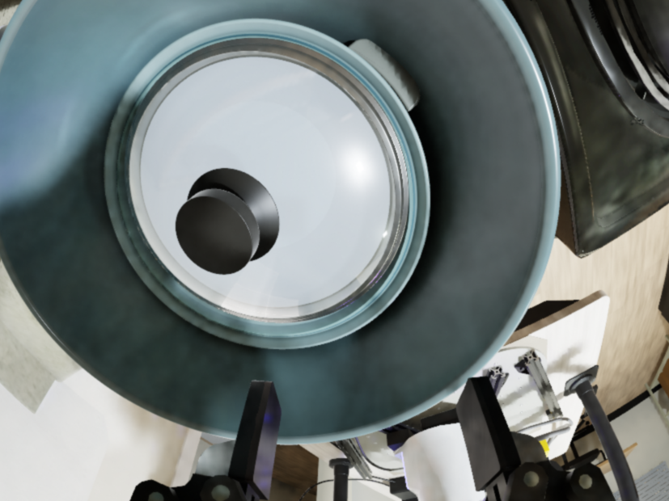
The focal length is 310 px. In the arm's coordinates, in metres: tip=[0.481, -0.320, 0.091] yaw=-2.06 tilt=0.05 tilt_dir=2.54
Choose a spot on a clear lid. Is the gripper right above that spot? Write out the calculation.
Clear lid: pixel (220, 154)
Where the gripper would land: (362, 261)
Gap right in the image ≈ -0.074 m
Gap up in the image ≈ 0.066 m
Image right, in the arm's axes = (cos(yaw), sin(yaw)) = (cos(-2.06), sin(-2.06)) = (-0.470, -0.883)
Image up, in the arm's axes = (-sin(yaw), cos(yaw)) = (0.883, -0.470)
Move = gap right × image right + gap up × image up = -0.074 × (-0.470, -0.883) + 0.066 × (0.883, -0.470) = (0.093, 0.034) m
Goal = tip + move = (0.481, -0.320) + (0.093, 0.034) = (0.574, -0.286) m
Distance to move = √(0.093² + 0.034²) = 0.099 m
Lined up (within 0.02 m)? 0.099 ≥ 0.02, so no
